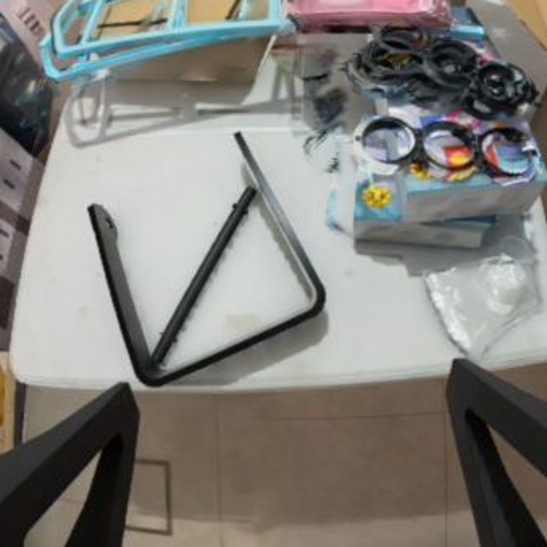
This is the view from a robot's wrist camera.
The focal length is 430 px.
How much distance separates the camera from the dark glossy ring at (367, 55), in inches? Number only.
14.8

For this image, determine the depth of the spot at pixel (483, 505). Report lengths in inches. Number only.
3.4

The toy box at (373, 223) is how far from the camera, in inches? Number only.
16.7

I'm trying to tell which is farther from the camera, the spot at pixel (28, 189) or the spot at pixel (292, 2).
spot at pixel (28, 189)

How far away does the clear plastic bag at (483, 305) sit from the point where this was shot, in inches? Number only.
15.6

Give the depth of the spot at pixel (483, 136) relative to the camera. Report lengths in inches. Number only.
13.6

